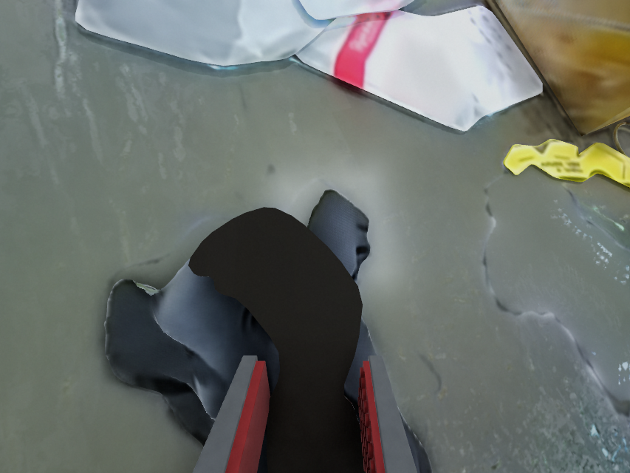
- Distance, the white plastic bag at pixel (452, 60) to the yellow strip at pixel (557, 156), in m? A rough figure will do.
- around 0.13m
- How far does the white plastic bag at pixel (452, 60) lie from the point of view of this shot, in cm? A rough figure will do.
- around 26cm
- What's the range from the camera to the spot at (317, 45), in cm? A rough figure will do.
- around 24cm
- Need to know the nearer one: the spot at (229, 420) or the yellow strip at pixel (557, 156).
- the spot at (229, 420)
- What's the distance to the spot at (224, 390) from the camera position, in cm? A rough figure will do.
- around 13cm
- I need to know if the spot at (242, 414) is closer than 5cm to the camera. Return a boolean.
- false
